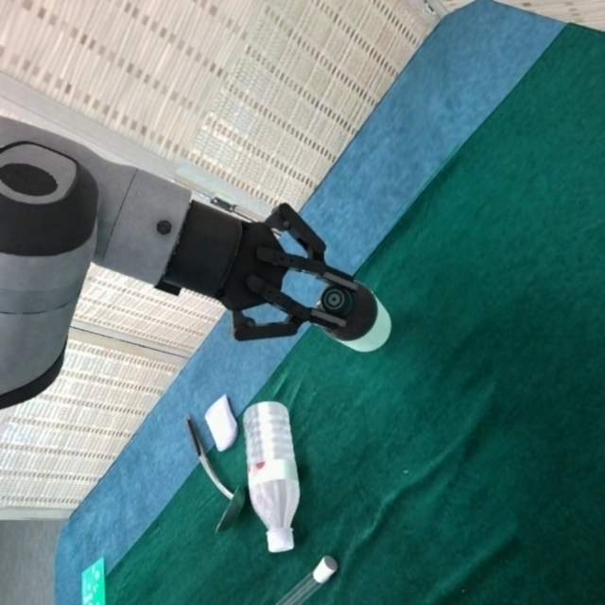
Operator: What is the distance between the camera and the green packet at (95, 596) in mm? Leave out the unit.
Robot: 1032
Operator: What's the range from the camera to the clear plastic bottle at (270, 419) in mm? Leave out the unit.
Robot: 729
Operator: How far is the ladle at (233, 511) from where the picture was taken in mm? Leave out the unit.
Robot: 743
Operator: What distance separates the point at (419, 352) from the camera in mm? Leave out the unit.
Robot: 639
Operator: What's the 3D distance the green packet at (95, 596) to the test tube at (296, 596) in mm? Leave out the unit.
Robot: 609
Operator: Estimate the real-world distance between the ladle at (233, 511) and the point at (592, 247). Measure in mm. Leave out the unit.
Robot: 578
Operator: Need depth of the test tube at (296, 596) from the camera. Measure in mm. Leave out the unit.
Robot: 641
